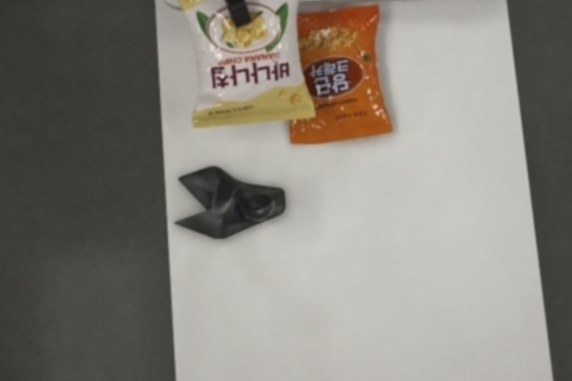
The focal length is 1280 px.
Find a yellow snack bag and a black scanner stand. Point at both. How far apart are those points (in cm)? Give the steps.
Yellow snack bag: at (266, 71), depth ≈ 196.3 cm
Black scanner stand: at (244, 200), depth ≈ 193.6 cm
Offset across the image ≈ 19.8 cm
Depth offset = 196.3 - 193.6 = 2.7 cm
Distance = √(offset across the image² + depth offset²) = √(19.8² + 2.7²) = 20.0 cm
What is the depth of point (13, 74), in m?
2.868
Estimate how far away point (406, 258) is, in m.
2.067
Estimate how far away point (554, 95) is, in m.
2.869
